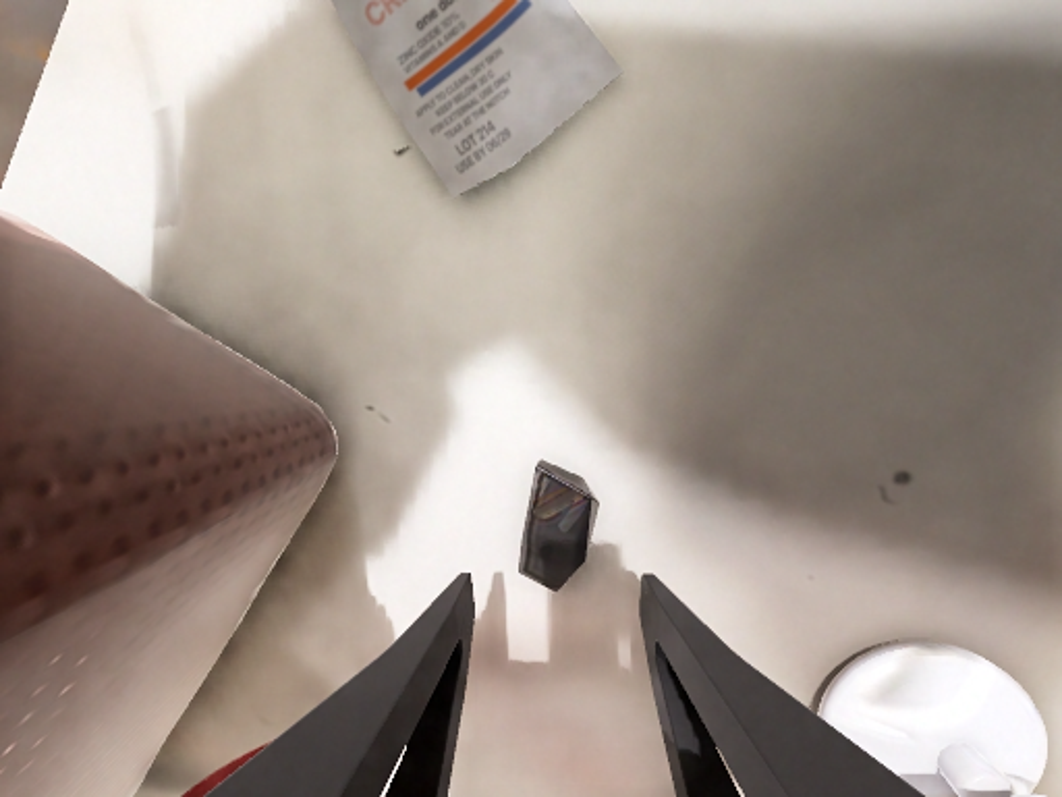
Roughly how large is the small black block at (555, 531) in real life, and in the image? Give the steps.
Actual span ≈ 4.0 cm
Endpoints: (543, 584), (570, 473)
Span in the image = sqrt((570 - 543)^2 + (584 - 473)^2) = 114 px
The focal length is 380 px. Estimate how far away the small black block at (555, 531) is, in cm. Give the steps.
Depth = focal length * actual span / span in the image = 380 * 4.0 / 114 = 13.3 cm
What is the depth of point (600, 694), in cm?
14.4
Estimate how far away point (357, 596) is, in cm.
15.5
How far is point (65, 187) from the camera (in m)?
0.151
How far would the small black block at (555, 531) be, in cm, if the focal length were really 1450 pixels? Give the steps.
Depth = focal length * actual span / span in the image = 1450 * 4.0 / 114 = 50.9 cm
